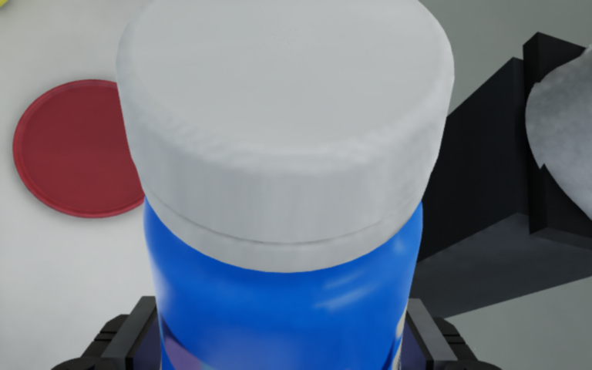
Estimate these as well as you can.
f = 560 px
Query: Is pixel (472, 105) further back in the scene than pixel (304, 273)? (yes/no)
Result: Yes.
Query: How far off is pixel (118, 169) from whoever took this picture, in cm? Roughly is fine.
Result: 33
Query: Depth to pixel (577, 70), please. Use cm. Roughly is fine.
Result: 40
